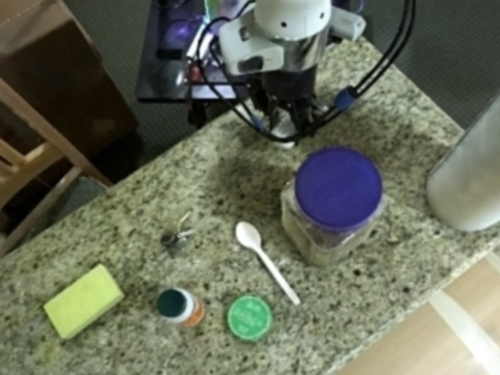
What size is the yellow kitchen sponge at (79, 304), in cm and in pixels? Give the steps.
Actual size ≈ 11.9 cm
Endpoints: (53, 324), (114, 279)
Apparent size = √((114 - 53)² + (324 - 279)²) = 76 px
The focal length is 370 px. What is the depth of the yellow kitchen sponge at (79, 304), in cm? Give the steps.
Depth = focal length · actual size / apparent size = 370 · 11.9 / 76 = 57.9 cm
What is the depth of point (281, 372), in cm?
57.9
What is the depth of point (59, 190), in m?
1.111
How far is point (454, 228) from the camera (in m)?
0.627
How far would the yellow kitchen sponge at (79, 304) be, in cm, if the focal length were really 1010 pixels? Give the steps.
Depth = focal length · actual size / apparent size = 1010 · 11.9 / 76 = 158.1 cm
